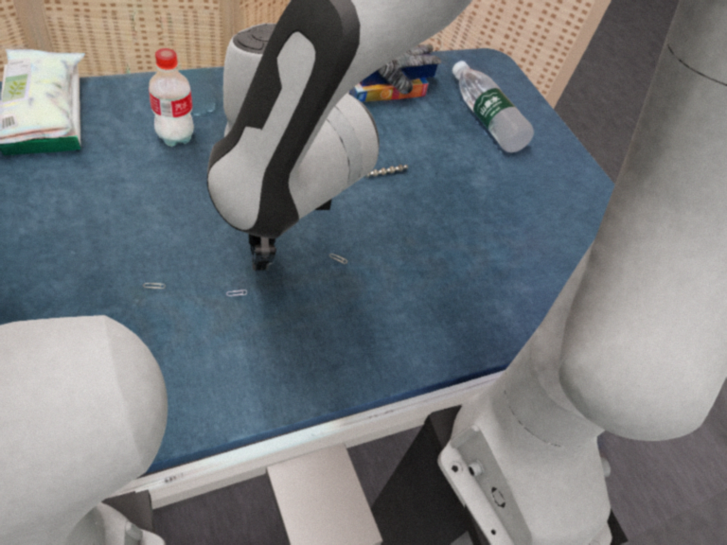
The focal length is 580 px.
Query: Which object lies further away from the lens, the white plastic package @ (35, 105) or the dark blue box @ (412, 72)?
Result: the dark blue box
Query: Which object lies further away from the lens, the clear water bottle @ (479, 92) or the point at (316, 175)?
Result: the clear water bottle @ (479, 92)
Query: Which object lies further away from the lens, the point at (328, 45) or the point at (202, 18)?
Result: the point at (202, 18)
Query: Which object lies further away from the lens, the point at (695, 63) or the point at (18, 34)?
Result: the point at (18, 34)
Query: So how far away from us is the point at (623, 279) in this picture? Round it. Spell it out.
Result: thirty-seven centimetres
Query: Can you tell how far the point at (682, 340) is from the camera? Round it. Spell it out.
Result: thirty-six centimetres
